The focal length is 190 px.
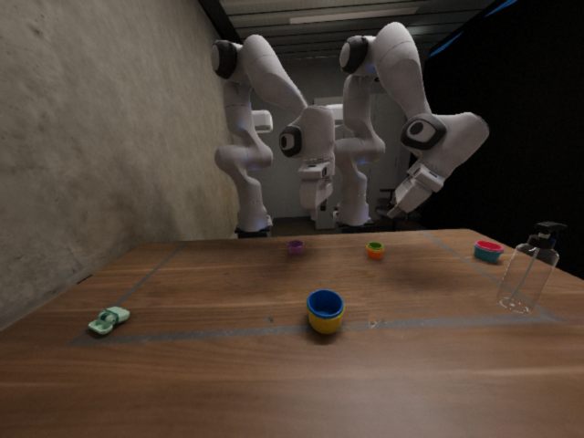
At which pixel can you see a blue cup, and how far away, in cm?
(330, 300), 42.6 cm

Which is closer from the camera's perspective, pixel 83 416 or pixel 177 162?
pixel 83 416

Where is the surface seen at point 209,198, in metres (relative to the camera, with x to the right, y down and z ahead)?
(-0.688, -0.171, 1.547)

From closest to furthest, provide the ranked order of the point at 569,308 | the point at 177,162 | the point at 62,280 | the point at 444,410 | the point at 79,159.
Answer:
the point at 444,410 < the point at 569,308 < the point at 62,280 < the point at 79,159 < the point at 177,162

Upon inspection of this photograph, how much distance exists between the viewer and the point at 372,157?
0.805m

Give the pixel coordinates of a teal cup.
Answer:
[491, 255]

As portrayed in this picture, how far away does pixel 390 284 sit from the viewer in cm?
50.5

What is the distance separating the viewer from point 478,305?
42.5 centimetres

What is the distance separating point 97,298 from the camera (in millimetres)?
516

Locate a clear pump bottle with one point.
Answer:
(538, 265)

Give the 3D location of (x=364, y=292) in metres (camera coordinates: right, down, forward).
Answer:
(0.188, 0.191, 0.482)

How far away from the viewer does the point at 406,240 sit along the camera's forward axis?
0.730 m

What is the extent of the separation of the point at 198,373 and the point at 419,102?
35.17 inches

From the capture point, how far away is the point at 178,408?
0.280 metres

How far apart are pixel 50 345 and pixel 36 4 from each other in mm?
922

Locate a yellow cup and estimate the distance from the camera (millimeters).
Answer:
[335,323], 370 millimeters

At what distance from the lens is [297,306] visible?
45.2cm

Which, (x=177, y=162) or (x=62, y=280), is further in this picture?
(x=177, y=162)

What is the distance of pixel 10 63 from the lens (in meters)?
0.477

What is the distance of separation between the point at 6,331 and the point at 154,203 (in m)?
0.611

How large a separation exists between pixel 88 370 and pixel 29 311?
353mm
